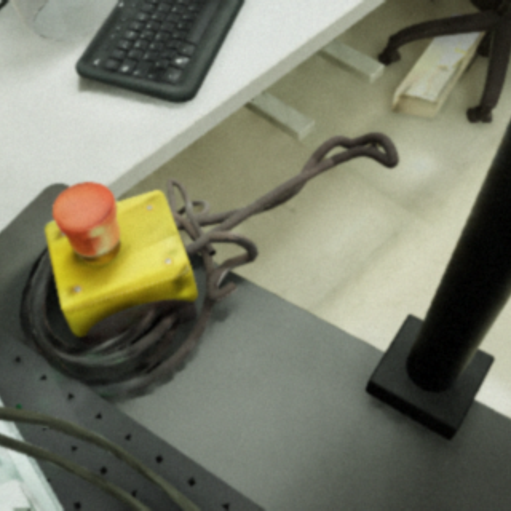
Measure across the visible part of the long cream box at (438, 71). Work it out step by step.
Physical size ≈ 11.5 cm
Endpoints: (418, 59), (455, 82)
Size in pixels = √((455 - 418)² + (82 - 59)²) = 44 px
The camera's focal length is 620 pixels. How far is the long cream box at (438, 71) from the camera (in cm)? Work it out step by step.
Depth = focal length · physical size / size in pixels = 620 · 11.5 / 44 = 162.0 cm
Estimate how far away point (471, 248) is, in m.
0.279
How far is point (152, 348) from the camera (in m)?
0.452
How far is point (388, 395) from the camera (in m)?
0.399
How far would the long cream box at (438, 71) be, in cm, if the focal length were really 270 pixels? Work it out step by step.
Depth = focal length · physical size / size in pixels = 270 · 11.5 / 44 = 70.6 cm
